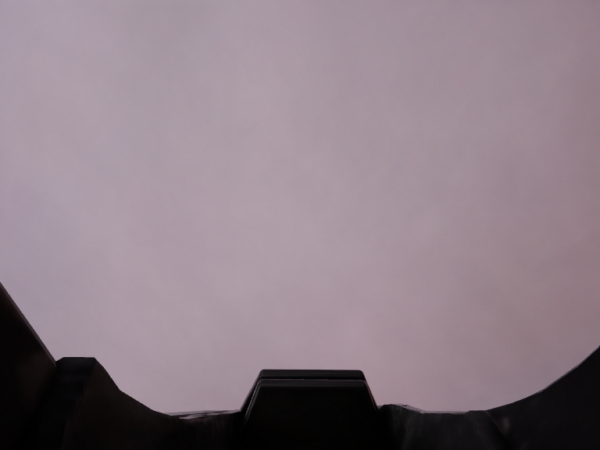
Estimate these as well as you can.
What's the z-distance of pixel column 119, row 411 from the camera? Give it in meters.
0.034
What is the distance between the camera and pixel column 401, row 437? Give it in meters.
0.078
does pixel column 187, row 444 sit further than 0.1 m away from the lens
Reply YES or NO.
NO
Tell me the distance between pixel column 44, row 407 and pixel column 119, row 411. Give it in meters.
0.007
